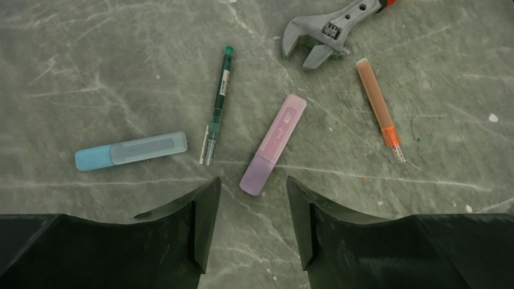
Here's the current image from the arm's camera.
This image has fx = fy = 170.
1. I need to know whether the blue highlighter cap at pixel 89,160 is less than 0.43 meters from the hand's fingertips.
Yes.
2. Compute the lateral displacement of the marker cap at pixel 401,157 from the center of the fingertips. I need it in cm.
Right 16 centimeters.
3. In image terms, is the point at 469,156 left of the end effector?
No.
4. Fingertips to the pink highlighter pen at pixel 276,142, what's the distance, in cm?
5 centimeters.
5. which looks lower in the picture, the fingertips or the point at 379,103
The fingertips.
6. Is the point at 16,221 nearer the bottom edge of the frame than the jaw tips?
Yes.
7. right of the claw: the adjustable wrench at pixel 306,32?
Yes.
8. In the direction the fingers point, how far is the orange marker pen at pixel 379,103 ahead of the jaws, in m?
0.08 meters.
